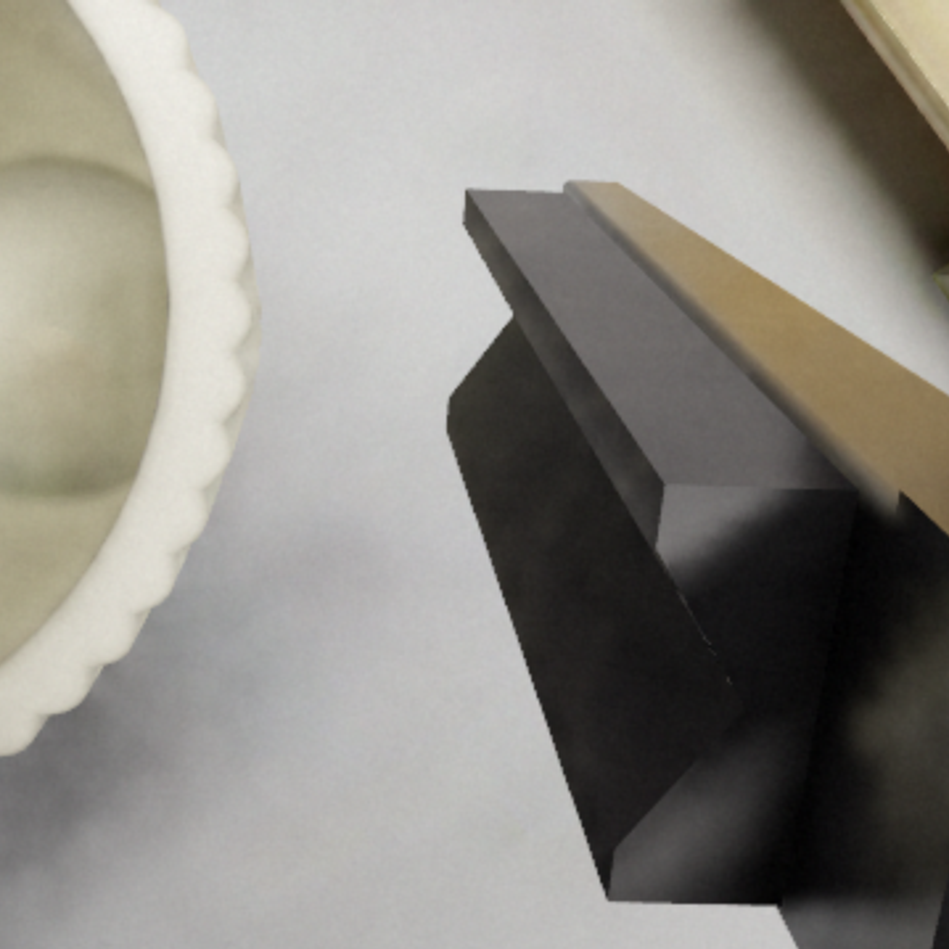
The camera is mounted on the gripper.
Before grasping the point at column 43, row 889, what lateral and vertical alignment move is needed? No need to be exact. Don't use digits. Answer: left: four centimetres, down: sixteen centimetres
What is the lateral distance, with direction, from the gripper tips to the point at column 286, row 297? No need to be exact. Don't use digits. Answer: right: one centimetre
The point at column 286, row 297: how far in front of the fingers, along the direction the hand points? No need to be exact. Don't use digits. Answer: eighteen centimetres
